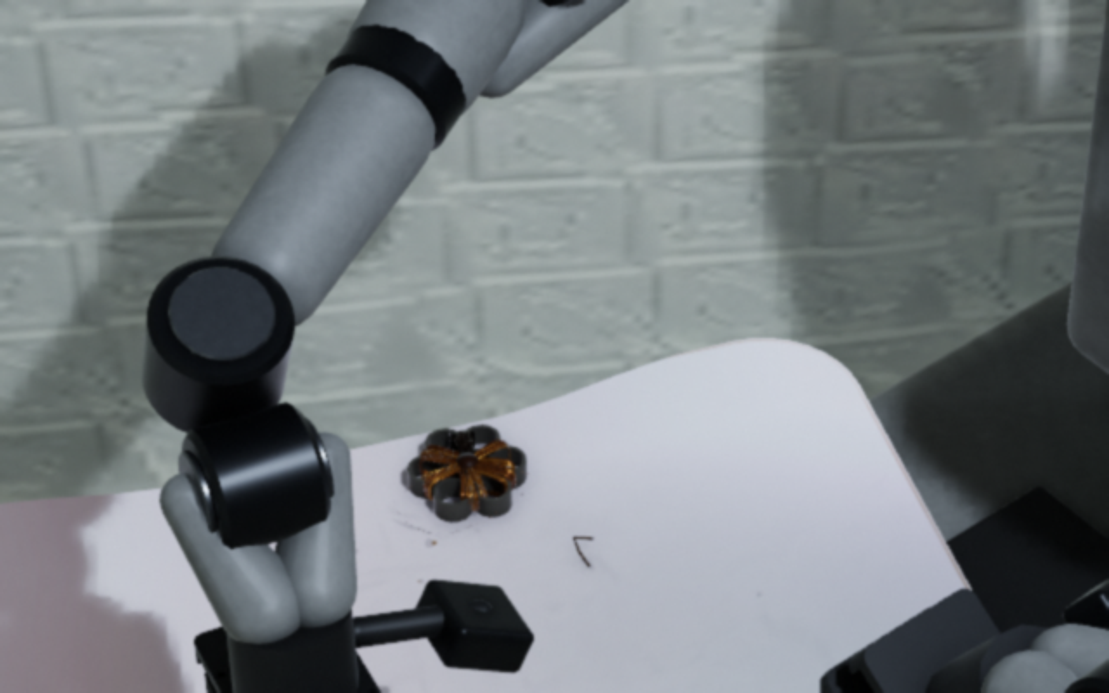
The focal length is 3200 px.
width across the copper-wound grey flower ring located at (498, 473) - 7 centimeters
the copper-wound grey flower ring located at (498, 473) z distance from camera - 175 centimeters
